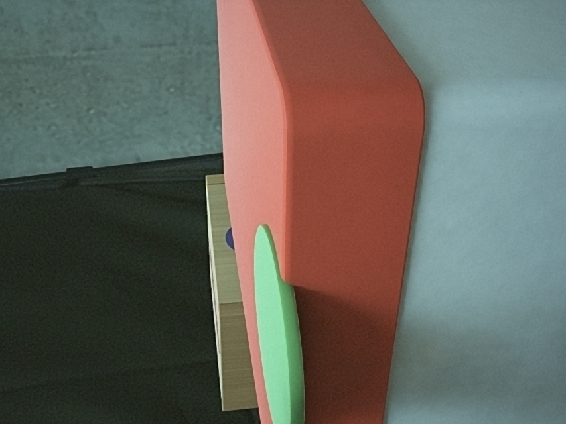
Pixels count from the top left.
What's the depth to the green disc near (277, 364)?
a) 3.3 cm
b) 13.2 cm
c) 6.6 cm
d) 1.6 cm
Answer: b
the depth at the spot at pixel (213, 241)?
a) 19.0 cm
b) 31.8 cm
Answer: b
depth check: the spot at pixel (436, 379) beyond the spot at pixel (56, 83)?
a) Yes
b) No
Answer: b
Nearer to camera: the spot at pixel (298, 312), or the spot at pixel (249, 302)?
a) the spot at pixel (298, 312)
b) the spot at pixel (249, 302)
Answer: a
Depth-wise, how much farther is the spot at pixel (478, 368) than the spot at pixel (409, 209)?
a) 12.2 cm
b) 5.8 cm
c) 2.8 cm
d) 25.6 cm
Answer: c
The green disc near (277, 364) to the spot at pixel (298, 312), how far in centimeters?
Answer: 1.3 cm.
